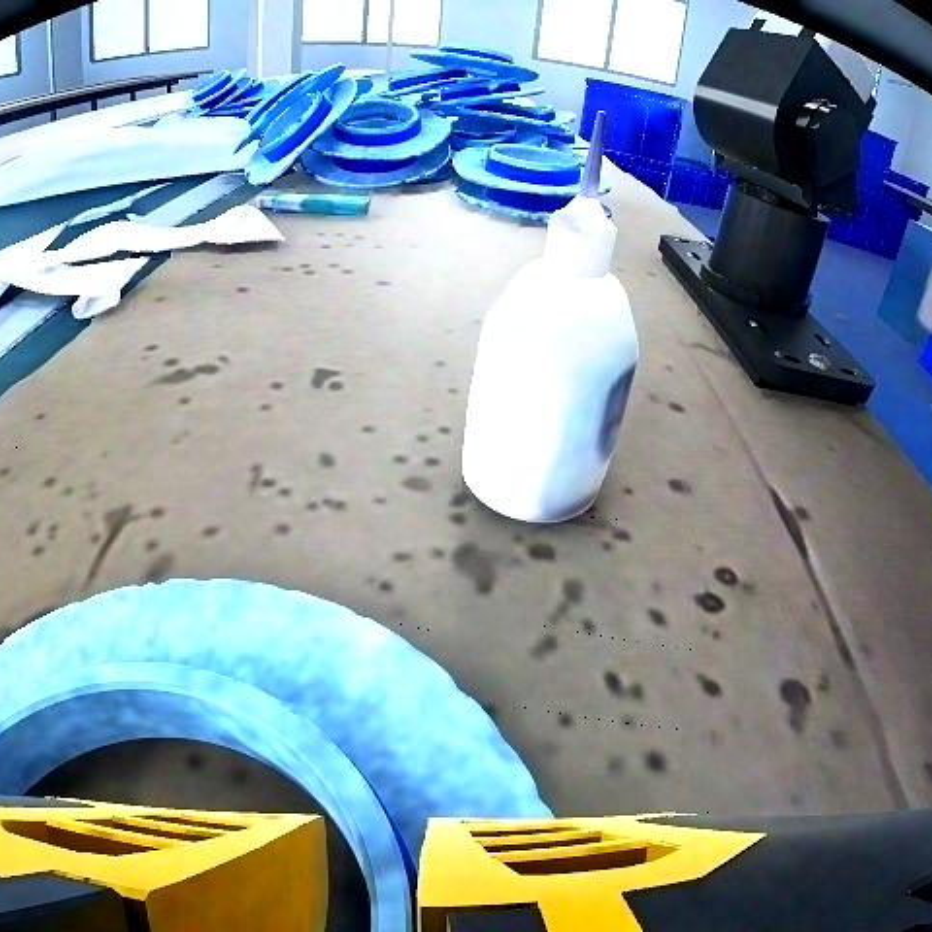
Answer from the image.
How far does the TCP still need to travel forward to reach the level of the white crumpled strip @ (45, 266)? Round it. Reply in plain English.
Only counting the approach direction, the white crumpled strip is forward of the fingertip plane by 19 cm.
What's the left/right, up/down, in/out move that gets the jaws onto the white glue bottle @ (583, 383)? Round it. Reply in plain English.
The move that takes the tool tip to the white glue bottle @ (583, 383), in its own frame, is 4 cm right, 8 cm up and 6 cm forward.
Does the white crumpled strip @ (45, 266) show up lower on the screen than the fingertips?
No.
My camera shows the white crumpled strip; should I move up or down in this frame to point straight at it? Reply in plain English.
As shown by the wrist cam, the gripper reaches the white crumpled strip in aim by moving up.
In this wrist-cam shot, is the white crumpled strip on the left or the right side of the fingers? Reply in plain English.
The lateral correction needed for the white crumpled strip is to the left.
